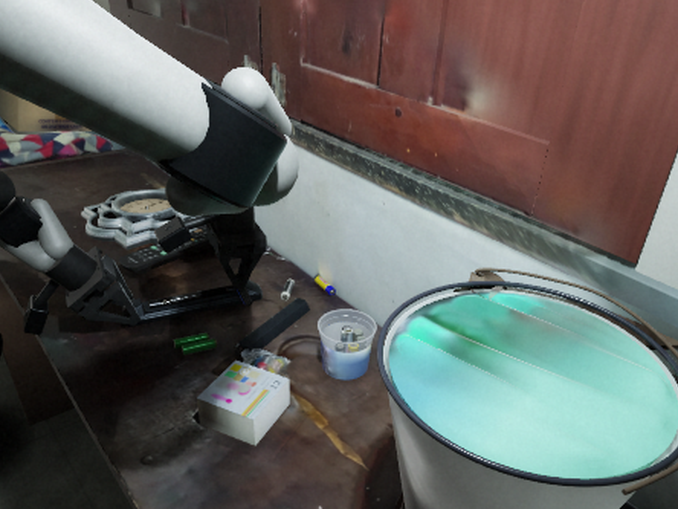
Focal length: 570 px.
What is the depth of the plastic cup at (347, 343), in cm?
82.7
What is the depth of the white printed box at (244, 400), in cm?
70.2
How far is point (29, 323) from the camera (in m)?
0.799
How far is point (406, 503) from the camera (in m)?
0.529
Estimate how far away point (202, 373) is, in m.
0.793
